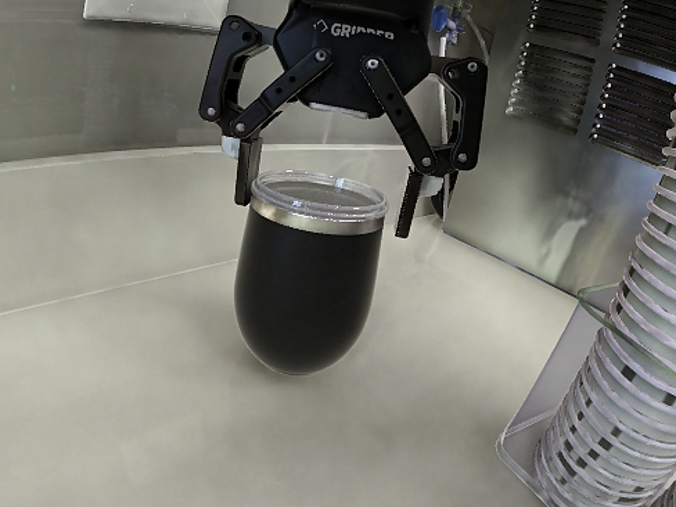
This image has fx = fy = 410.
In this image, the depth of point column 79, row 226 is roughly 25.8cm.
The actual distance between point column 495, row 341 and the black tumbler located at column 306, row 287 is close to 20.7cm.
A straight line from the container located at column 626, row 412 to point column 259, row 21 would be 37.4cm long.
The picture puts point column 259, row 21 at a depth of 30.6cm.
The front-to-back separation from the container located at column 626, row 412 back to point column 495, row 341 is 19.4cm.
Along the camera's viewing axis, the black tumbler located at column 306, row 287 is 20.9cm out.
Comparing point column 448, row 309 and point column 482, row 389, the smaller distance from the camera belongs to point column 482, row 389.
